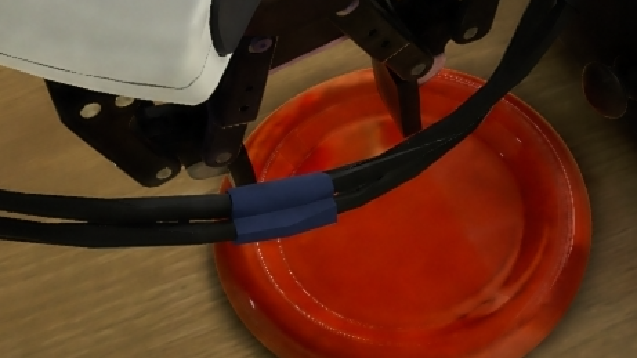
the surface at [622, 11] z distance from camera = 503 mm
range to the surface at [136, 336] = 506 mm
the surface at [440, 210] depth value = 525 mm
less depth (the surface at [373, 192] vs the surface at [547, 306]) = The surface at [373, 192]
